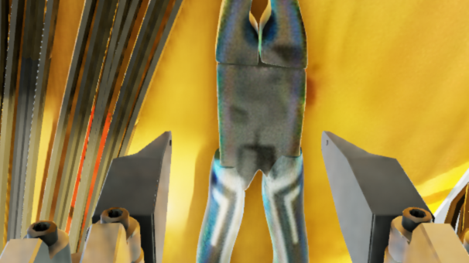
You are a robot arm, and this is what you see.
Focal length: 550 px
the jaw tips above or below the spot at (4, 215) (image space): above
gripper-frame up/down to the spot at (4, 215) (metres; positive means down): 0.062
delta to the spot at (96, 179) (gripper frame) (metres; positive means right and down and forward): [-0.060, 0.038, 0.044]
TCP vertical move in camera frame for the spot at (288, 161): down
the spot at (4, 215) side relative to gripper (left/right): left
